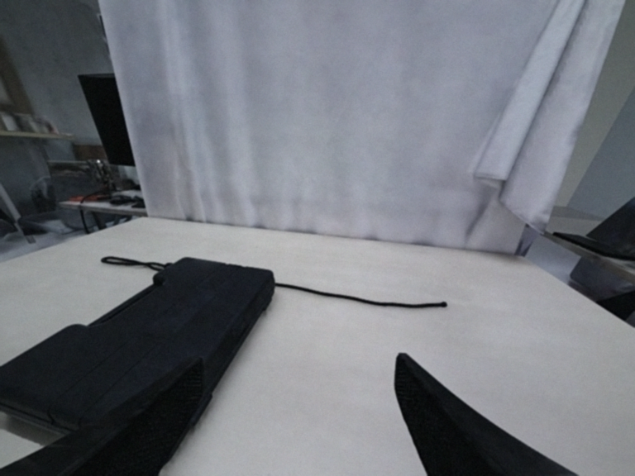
fingertip-to-spot at <224, 429> lateral offset = 93 millimetres left
the black cord located at <443, 303> lateral position vs fingertips = 264 millimetres right
the spot at <215, 383> sideways correction = 117 millimetres left
sideways and up-down gripper shift to the spot at <24, 431> = 299 millimetres left, 147 millimetres down
the spot at <24, 431> along-axis offset from the gripper tips = 86 millimetres
